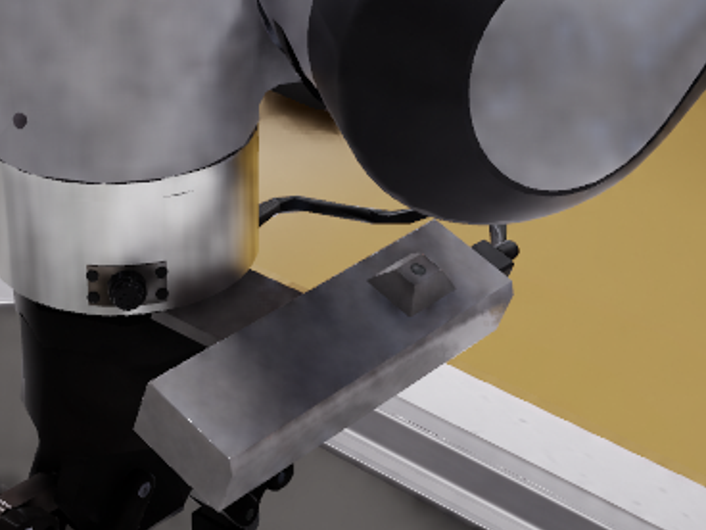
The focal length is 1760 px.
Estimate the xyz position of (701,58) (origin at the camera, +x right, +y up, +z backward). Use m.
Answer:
(0.089, 0.053, -0.468)

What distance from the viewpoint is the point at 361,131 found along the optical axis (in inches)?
18.07

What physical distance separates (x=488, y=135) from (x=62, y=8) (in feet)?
0.415

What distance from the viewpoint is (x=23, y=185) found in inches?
20.44

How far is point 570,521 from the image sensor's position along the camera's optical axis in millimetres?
710

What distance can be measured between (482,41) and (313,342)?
0.412ft

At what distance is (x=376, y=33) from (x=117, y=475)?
21.2cm

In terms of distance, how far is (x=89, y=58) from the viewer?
49.2 cm

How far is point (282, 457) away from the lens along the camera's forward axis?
1.657 feet

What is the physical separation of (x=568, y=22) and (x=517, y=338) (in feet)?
6.522

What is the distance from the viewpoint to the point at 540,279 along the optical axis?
2.547m

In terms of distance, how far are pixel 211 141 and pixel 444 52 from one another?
10.6cm

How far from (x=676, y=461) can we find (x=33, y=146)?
178.2 cm

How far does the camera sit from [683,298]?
253.0cm

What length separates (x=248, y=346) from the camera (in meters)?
0.514

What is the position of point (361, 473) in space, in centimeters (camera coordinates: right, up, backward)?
(0.3, -8.6, -74.2)

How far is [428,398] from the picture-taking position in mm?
779

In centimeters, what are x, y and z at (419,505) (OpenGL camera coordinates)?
(2.6, -9.7, -72.8)
